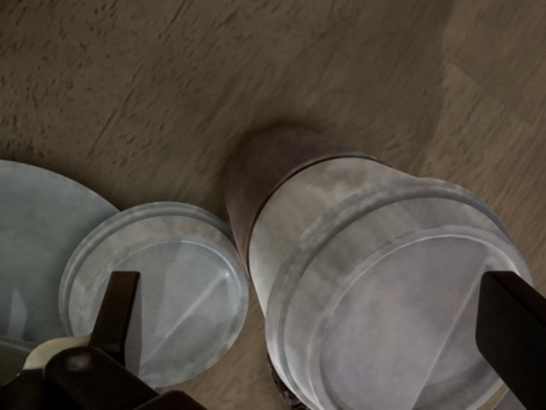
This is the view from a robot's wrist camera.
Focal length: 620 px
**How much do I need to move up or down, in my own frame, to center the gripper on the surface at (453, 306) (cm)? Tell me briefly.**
A correction of 1.8 centimeters down.

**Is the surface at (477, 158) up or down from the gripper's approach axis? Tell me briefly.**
Move the gripper down.

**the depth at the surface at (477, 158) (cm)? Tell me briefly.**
Close to 33.1 centimeters.

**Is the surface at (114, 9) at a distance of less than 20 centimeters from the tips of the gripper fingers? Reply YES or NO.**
YES

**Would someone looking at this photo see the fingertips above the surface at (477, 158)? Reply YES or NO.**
NO.

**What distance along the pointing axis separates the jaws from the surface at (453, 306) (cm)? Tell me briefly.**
1.4 centimeters ahead.

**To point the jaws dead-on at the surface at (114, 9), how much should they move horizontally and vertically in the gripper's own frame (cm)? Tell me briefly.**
You'd move 6.3 centimeters left and 6.5 centimeters up.

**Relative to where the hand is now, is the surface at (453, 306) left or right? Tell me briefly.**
I'd say right.

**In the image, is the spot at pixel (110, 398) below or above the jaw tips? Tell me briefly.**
In the image, the spot at pixel (110, 398) is below the jaw tips.

